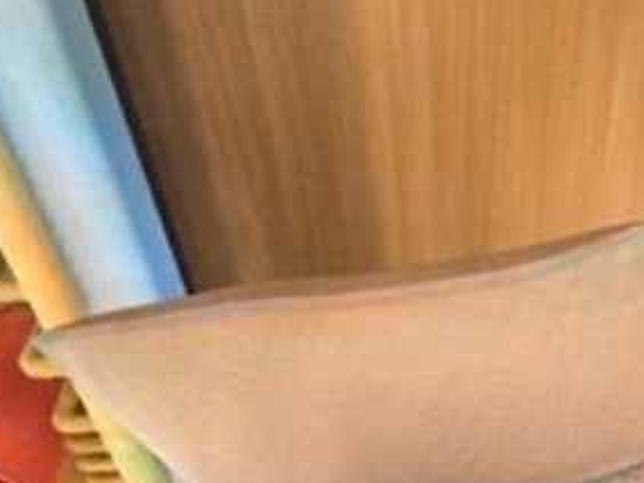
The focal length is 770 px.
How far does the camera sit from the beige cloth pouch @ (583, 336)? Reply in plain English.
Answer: About 83 mm from the camera.
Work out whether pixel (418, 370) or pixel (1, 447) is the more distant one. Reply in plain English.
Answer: Probably pixel (1, 447).
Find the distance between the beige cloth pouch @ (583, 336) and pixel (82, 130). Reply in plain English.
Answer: My estimate is 108 mm.
